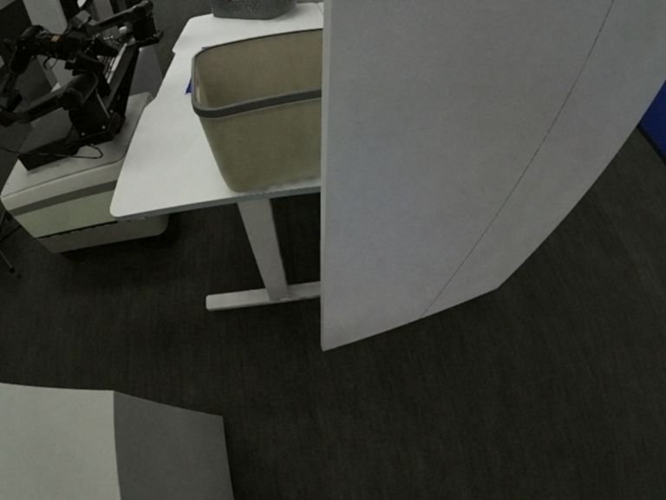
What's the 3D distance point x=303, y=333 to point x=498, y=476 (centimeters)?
Approx. 95.3 centimeters
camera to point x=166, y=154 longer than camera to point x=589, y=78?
Yes
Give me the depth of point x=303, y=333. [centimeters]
Approx. 121.5 centimeters
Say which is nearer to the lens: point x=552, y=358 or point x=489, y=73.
Point x=489, y=73
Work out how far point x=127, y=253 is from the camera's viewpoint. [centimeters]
Approx. 136.1 centimeters
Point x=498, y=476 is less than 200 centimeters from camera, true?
Yes
